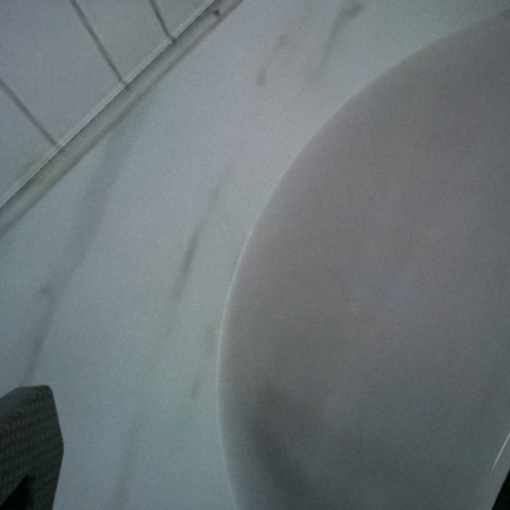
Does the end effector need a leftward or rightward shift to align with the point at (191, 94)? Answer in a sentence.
I'm going with left.
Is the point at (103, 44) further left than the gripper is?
yes
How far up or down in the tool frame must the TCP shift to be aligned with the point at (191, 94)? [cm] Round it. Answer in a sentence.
You'd move 6 centimeters down.
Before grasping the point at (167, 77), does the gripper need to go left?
yes
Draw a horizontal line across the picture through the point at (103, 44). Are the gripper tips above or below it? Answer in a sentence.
In the picture, the gripper tips are below the point at (103, 44).
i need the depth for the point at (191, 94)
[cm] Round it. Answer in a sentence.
It's about 47 centimeters away.
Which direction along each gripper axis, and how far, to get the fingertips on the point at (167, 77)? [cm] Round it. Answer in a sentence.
Shift 7 centimeters left, 5 centimeters down and 43 centimeters forward.
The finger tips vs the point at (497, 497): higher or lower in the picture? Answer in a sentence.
The finger tips are higher in the picture.
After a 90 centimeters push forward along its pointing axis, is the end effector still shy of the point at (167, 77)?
no
